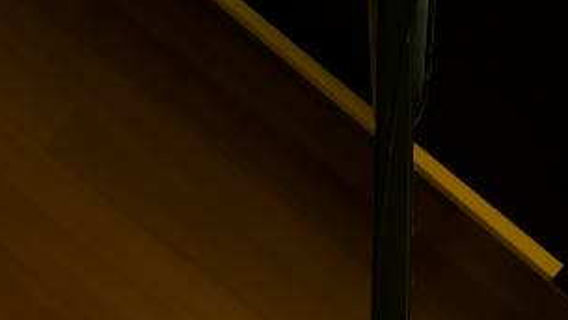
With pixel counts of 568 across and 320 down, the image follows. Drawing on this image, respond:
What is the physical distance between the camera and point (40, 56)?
2.208 m

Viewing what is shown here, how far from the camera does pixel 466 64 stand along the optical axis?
1436 mm

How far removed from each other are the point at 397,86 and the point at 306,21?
22.43 inches

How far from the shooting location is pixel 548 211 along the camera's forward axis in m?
1.411

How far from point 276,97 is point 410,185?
49.77 inches

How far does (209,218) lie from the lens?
7.090ft

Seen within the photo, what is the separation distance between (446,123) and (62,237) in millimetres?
825

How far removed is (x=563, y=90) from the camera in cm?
142.8

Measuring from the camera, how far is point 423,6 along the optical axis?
44.79 inches

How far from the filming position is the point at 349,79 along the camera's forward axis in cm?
143.8

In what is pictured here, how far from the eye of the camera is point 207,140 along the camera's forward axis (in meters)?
2.179

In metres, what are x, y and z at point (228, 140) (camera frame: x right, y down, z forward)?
(-0.060, -0.021, 2.178)

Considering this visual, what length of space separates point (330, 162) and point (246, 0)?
726 millimetres

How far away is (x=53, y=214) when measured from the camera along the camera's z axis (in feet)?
7.123

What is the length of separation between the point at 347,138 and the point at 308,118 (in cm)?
4.8

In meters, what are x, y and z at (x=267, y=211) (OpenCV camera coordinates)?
(-0.018, 0.055, 2.159)

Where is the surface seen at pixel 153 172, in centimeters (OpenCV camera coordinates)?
(-14.1, 1.3, 217.5)
